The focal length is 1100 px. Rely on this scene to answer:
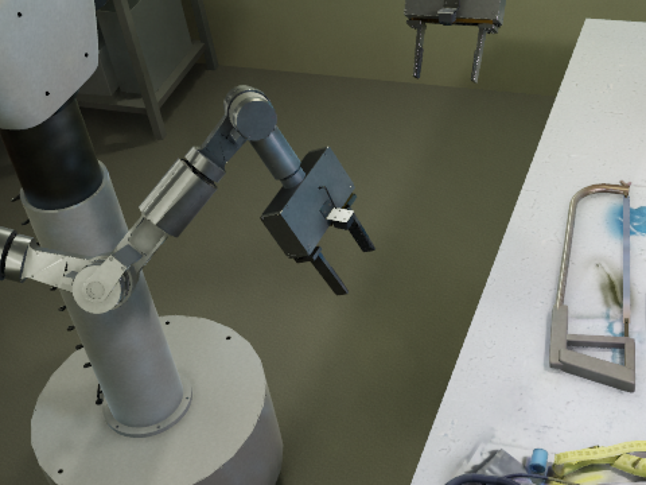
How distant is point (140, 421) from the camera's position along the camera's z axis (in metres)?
2.262

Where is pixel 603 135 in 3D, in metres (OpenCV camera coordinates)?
(0.520, -0.198, 2.033)

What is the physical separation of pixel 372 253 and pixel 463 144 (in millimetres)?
525

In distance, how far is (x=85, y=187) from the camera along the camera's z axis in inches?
74.61

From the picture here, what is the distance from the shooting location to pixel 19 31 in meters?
1.624

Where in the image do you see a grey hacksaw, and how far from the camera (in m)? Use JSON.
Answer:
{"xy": [607, 373], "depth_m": 1.586}

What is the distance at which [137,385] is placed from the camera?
2.194 meters

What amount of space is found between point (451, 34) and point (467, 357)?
1.894m

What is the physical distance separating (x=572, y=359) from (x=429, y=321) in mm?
1155

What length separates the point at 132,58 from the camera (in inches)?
131.09

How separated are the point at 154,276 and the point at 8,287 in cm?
42.3

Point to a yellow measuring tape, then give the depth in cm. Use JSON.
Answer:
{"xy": [618, 450], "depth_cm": 148.2}

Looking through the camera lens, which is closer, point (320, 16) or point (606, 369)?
point (606, 369)

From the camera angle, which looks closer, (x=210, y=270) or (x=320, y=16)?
(x=210, y=270)

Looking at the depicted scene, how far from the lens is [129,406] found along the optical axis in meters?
2.231

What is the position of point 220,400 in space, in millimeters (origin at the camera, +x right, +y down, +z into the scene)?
(-217, 333, 2315)

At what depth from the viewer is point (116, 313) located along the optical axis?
2.062 metres

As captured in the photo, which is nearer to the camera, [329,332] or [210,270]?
[329,332]

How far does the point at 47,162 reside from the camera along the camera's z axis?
183.0 cm
